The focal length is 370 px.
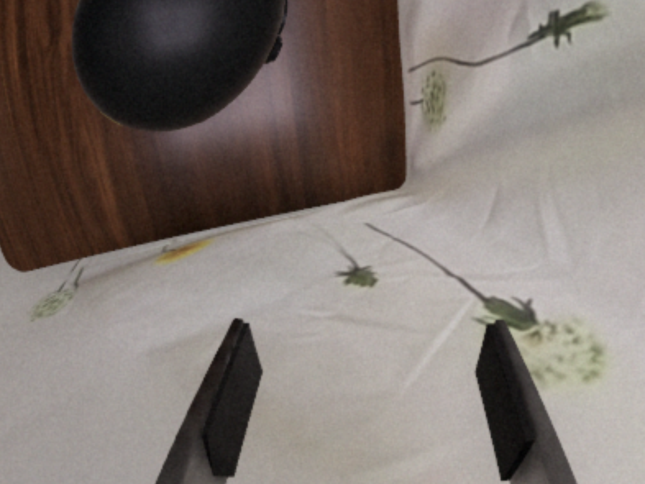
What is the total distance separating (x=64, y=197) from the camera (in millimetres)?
387

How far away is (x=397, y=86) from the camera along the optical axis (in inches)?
18.21

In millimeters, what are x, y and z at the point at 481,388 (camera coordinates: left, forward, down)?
(-60, 127, 57)

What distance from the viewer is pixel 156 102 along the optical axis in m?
0.276

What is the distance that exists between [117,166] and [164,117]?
14.7 centimetres

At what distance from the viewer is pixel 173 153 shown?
41.3 cm

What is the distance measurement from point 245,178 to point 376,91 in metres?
0.203

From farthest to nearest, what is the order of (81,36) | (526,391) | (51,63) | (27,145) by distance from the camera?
(27,145), (51,63), (81,36), (526,391)

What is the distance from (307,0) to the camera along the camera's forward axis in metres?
0.381

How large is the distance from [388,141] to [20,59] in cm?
49.5

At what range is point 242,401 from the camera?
12.4cm

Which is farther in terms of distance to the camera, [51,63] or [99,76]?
[51,63]

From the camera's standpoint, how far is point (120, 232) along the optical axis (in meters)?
0.429

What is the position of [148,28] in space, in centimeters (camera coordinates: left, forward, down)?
(13.7, 22.9, -15.5)

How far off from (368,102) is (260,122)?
0.144 m

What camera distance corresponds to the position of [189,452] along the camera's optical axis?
0.088 metres

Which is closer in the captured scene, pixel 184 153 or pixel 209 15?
pixel 209 15

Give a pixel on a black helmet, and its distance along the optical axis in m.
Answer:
(146,28), 0.229 m
